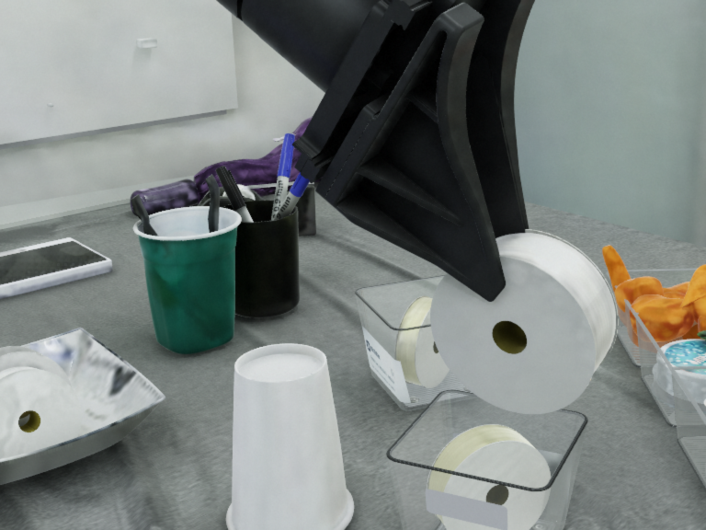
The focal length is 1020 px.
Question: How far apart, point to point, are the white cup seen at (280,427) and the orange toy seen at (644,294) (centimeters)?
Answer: 39.9 centimeters

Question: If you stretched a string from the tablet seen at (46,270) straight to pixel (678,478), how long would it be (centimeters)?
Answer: 74.2 centimeters

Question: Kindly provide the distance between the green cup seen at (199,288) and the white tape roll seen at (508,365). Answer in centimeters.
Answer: 53.7 centimeters

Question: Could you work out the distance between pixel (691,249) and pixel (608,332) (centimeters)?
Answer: 83.0 centimeters

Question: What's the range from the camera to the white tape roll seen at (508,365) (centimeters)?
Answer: 43.7 centimeters

